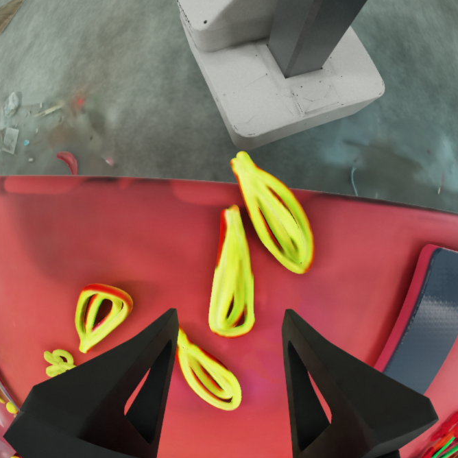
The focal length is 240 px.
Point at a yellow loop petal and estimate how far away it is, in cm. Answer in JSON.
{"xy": [230, 257], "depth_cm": 12.5}
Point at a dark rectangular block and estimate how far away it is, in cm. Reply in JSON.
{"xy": [457, 277], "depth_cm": 11.3}
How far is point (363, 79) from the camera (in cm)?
54.9
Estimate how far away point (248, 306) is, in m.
0.130
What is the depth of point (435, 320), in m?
0.116
